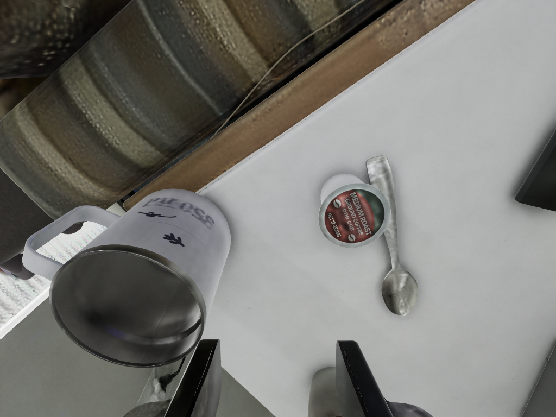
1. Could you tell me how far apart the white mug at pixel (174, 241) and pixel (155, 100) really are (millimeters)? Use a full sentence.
In the real scene, the white mug at pixel (174, 241) and pixel (155, 100) are separated by 152 millimeters, point to point.
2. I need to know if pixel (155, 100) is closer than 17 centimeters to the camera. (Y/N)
N
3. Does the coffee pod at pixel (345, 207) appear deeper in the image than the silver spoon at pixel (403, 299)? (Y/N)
N
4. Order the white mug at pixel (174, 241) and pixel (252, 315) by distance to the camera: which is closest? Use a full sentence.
Of the white mug at pixel (174, 241) and pixel (252, 315), nearest the camera position is the white mug at pixel (174, 241).
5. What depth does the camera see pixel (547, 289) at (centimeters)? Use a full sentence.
Seen from the camera, pixel (547, 289) lies at a depth of 27.3 centimeters.
